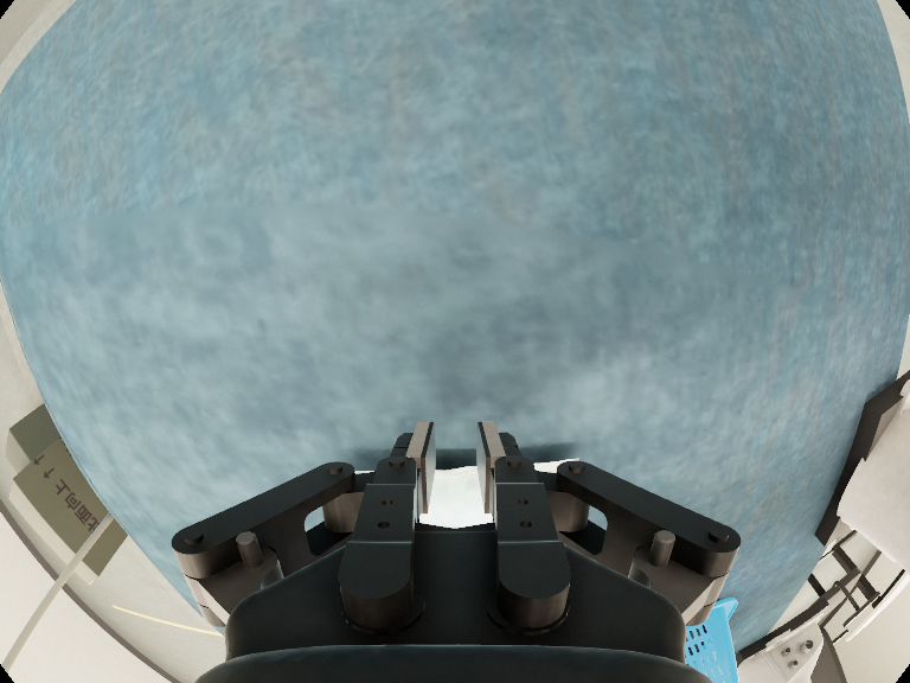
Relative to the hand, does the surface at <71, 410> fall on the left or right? For the surface at <71, 410>, it's left.
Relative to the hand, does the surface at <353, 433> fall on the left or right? For the surface at <353, 433>, it's left.
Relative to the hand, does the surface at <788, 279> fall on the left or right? For the surface at <788, 279>, it's right.
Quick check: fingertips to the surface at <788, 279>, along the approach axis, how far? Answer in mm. Something like 14 mm.
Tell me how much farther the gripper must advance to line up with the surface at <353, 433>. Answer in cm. Estimated 2.4 cm.
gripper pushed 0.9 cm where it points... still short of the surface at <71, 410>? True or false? True
